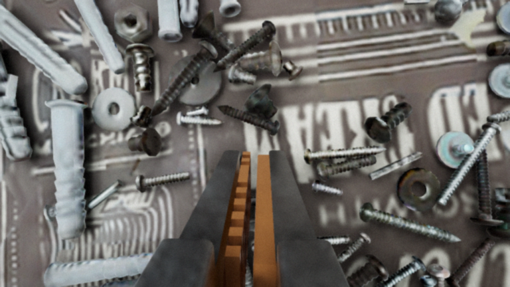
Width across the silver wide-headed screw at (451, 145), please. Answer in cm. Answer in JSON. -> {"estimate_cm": 1.1}
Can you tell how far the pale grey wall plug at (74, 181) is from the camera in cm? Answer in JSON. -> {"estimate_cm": 7.5}
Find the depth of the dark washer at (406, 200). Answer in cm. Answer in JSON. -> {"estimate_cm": 7.8}
